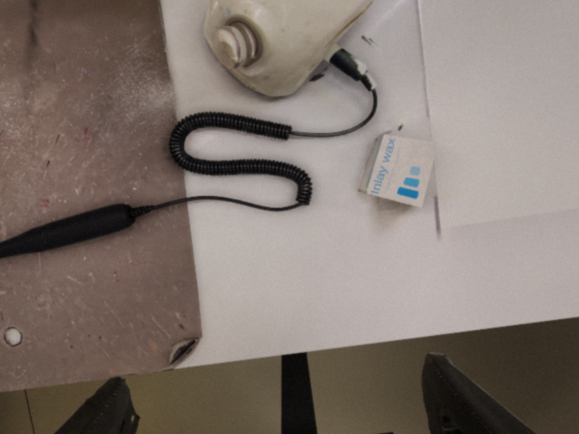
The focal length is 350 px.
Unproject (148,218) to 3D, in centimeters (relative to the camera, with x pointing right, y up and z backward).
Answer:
(-14.4, -0.1, -36.1)

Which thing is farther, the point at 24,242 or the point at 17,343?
the point at 17,343

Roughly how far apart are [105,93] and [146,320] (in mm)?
234

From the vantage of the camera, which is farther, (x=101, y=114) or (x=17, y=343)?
(x=17, y=343)

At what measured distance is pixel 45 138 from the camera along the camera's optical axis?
349 millimetres

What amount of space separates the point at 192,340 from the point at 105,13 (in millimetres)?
335

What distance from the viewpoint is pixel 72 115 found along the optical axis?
0.35 meters

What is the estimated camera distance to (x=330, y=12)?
0.29 metres

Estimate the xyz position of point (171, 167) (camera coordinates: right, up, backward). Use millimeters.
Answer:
(-119, 50, -355)

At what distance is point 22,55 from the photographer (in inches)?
13.35

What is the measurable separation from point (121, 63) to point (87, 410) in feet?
1.14

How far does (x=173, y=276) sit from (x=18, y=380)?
0.20 metres

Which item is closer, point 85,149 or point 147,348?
point 85,149

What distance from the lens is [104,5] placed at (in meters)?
0.34

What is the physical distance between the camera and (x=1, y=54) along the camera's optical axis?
339mm

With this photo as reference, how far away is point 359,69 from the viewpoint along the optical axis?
324 millimetres

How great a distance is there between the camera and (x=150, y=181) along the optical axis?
1.168ft
